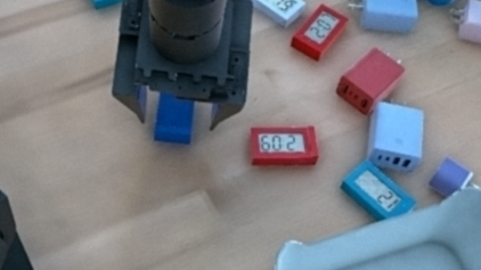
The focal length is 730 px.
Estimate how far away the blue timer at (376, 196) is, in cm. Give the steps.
Physical size ≈ 3.6 cm
Endpoints: (365, 210), (390, 180)
Size in the image = √((390 − 365)² + (210 − 180)²) = 39 px
Distance from the camera = focal length × physical size / size in the image = 730 × 3.6 / 39 = 67.4 cm
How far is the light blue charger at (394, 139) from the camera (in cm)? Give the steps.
Physical size ≈ 6.0 cm
Endpoints: (392, 169), (398, 106)
Size in the image = √((398 − 392)² + (169 − 106)²) = 63 px
Distance from the camera = focal length × physical size / size in the image = 730 × 6.0 / 63 = 69.5 cm
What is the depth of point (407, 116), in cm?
68.5
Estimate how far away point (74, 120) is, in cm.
67.7
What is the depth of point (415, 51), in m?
0.768
